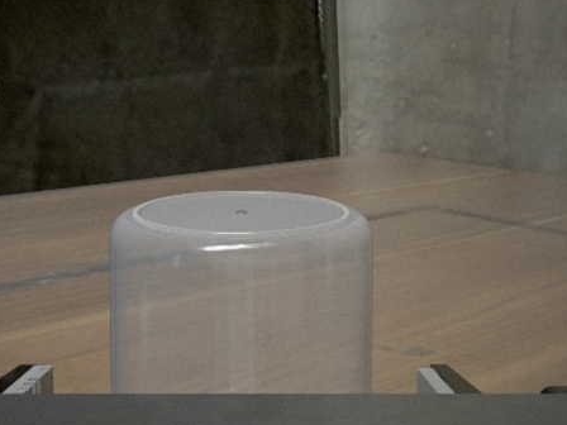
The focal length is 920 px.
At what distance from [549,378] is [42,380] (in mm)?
256

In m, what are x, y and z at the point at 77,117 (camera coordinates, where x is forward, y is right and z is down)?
(0.847, -0.191, -0.089)

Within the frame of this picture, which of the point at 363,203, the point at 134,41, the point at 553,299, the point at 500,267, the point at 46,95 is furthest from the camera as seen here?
the point at 134,41

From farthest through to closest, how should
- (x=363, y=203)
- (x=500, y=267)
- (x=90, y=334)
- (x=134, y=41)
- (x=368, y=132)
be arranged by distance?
1. (x=368, y=132)
2. (x=134, y=41)
3. (x=363, y=203)
4. (x=500, y=267)
5. (x=90, y=334)

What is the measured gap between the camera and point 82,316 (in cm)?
45.8

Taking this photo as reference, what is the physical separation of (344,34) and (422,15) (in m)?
0.12

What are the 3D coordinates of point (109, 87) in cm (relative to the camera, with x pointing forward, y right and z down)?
(86.8, -16.5, -11.8)

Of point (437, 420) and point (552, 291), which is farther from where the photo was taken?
point (552, 291)

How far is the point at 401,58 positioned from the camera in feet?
3.45

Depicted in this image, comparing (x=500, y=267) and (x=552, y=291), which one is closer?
(x=552, y=291)

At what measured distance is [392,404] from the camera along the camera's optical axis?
0.336ft

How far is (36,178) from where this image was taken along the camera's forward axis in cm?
82.1

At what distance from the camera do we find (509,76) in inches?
37.22

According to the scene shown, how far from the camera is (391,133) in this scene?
1077 mm

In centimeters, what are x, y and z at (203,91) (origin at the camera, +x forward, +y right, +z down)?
(94.6, -8.3, -12.5)

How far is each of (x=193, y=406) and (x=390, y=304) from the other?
390 millimetres

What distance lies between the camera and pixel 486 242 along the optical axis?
62.8 centimetres

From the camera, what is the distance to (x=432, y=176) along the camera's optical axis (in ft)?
2.98

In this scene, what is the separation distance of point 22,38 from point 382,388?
0.56 metres

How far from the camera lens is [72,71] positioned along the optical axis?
0.84 metres

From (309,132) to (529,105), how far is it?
0.815ft

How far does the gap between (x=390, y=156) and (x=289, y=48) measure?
16.8 centimetres

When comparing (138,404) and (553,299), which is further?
(553,299)
